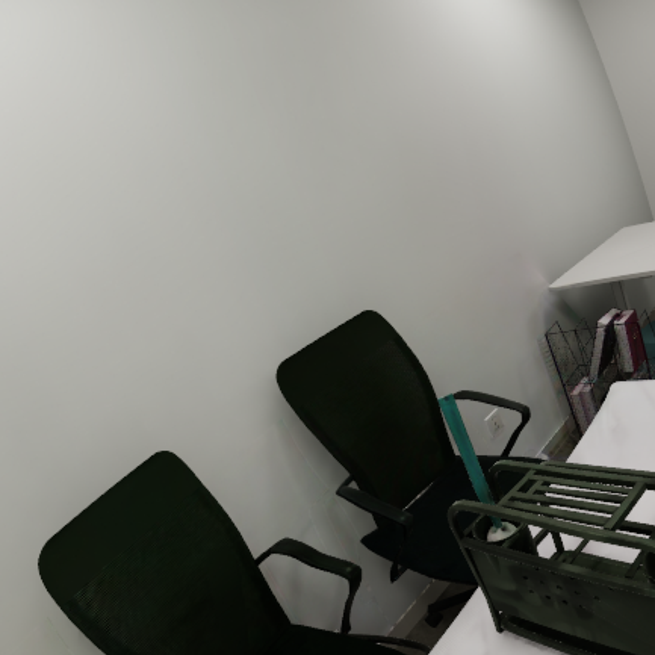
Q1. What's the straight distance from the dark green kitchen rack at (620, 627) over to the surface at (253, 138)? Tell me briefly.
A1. Around 1.59m, point to point.

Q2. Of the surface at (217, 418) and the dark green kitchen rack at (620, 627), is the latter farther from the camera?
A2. No.

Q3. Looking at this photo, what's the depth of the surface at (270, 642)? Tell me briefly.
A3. It's about 1.27m away.

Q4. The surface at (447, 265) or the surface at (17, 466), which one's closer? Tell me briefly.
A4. Should be the surface at (17, 466).

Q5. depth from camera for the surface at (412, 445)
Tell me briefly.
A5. I'd estimate 1.65m.

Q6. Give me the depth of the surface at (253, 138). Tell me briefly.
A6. Roughly 1.65m.

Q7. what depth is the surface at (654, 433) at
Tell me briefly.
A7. It's 0.96m away.

